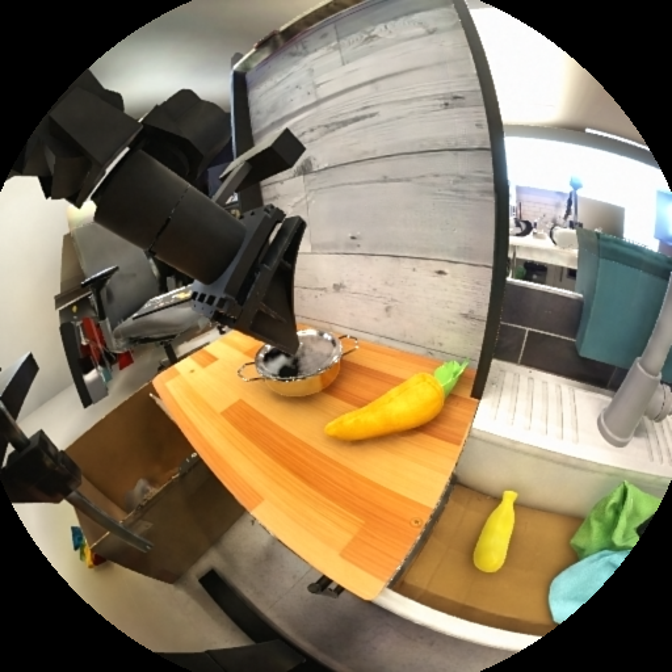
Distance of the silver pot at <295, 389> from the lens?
24.3 cm
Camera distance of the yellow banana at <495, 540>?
13.5 cm
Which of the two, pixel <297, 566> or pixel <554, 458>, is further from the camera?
pixel <297, 566>
